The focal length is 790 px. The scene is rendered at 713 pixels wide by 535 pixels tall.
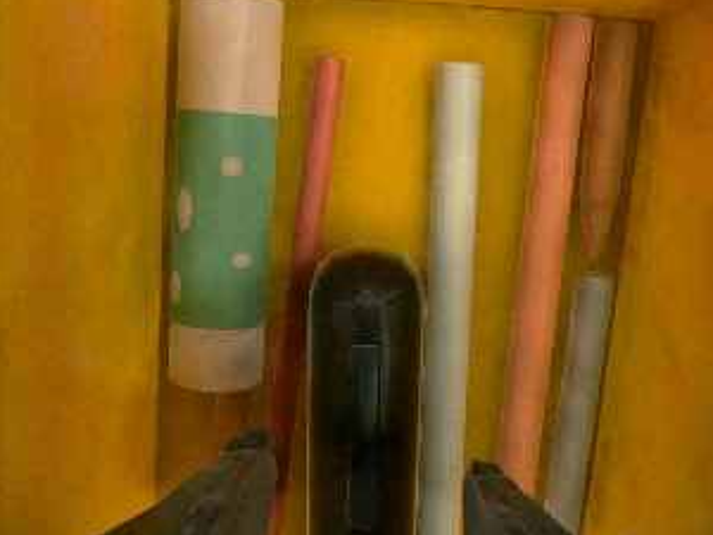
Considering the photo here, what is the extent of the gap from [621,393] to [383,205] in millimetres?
64

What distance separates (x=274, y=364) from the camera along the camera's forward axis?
17.8 centimetres

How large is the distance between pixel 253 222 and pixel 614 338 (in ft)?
0.272

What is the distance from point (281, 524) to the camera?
0.591 ft

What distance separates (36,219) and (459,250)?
0.086m

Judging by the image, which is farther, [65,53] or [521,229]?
[521,229]

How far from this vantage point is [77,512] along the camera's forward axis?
0.131 metres

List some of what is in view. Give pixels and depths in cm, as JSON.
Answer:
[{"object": "light orange writing utensil", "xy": [526, 384], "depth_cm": 16.9}, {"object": "short grey pen", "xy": [583, 381], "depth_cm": 17.0}, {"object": "orange-brown pen", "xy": [597, 210], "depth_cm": 16.4}]

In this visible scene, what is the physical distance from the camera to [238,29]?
0.485ft

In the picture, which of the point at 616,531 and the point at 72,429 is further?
the point at 616,531

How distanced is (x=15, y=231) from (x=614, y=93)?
0.380 feet

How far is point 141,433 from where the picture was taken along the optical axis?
6.66 inches

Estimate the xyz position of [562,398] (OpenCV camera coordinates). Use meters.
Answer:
(0.045, 0.029, 0.173)

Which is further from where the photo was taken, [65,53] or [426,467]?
[426,467]

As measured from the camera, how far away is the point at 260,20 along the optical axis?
0.490 feet

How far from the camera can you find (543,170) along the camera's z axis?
0.162 meters

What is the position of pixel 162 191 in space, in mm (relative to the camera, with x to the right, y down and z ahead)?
(-42, -16, 173)

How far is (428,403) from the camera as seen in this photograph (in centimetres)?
17.1
